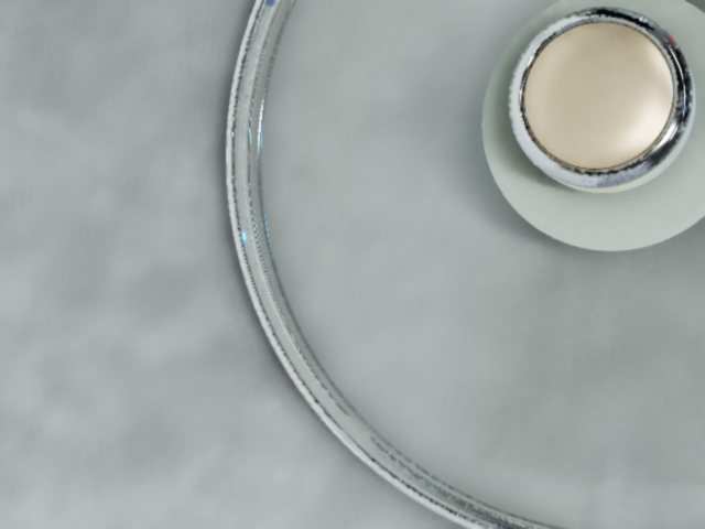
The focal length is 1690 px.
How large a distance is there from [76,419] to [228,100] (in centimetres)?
10.7

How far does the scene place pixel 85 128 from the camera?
1.729ft

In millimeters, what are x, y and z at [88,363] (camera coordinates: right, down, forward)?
(-81, 30, 516)

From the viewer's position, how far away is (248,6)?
20.30 inches

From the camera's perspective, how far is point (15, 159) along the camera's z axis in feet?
1.748

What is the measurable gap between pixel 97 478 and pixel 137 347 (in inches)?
1.63

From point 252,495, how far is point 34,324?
89 mm

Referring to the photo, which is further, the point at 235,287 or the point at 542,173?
the point at 235,287

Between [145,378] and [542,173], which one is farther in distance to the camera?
[145,378]

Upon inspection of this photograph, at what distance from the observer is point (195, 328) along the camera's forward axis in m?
0.507

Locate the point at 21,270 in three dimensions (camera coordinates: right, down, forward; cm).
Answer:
(-10.3, 0.2, 52.7)

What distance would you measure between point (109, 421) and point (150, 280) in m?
0.044

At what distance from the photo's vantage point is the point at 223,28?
0.517 metres

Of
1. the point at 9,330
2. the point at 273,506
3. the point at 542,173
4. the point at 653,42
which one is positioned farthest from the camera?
the point at 9,330

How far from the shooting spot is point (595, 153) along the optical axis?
415 mm

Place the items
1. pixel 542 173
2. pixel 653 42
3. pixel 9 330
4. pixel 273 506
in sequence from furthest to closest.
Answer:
pixel 9 330 > pixel 273 506 > pixel 542 173 > pixel 653 42

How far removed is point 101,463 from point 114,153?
0.095m

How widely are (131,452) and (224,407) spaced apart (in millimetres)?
32

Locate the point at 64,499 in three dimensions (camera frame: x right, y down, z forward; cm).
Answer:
(-8.7, 7.1, 51.3)

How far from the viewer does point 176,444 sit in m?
0.504

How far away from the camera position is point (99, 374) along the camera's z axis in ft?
1.689

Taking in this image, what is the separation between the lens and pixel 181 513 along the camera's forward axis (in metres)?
0.501

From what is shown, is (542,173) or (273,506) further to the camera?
(273,506)
